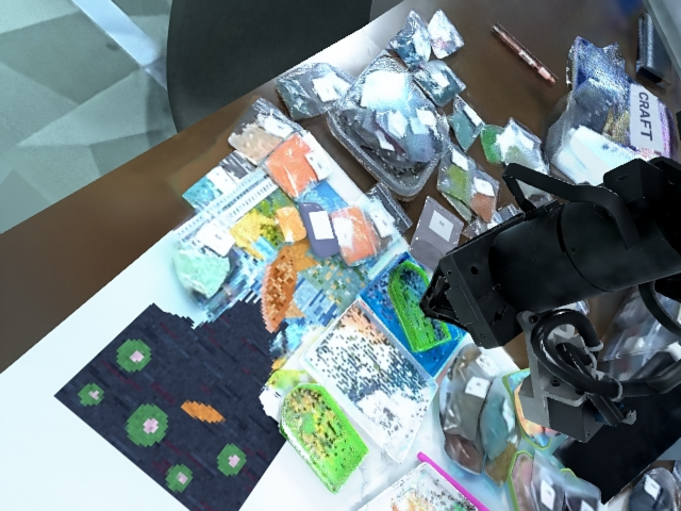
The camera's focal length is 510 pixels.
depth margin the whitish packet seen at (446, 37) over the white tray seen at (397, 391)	22.0cm.
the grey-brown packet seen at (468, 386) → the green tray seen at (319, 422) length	15.8cm.
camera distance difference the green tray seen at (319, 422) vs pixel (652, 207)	17.9cm.
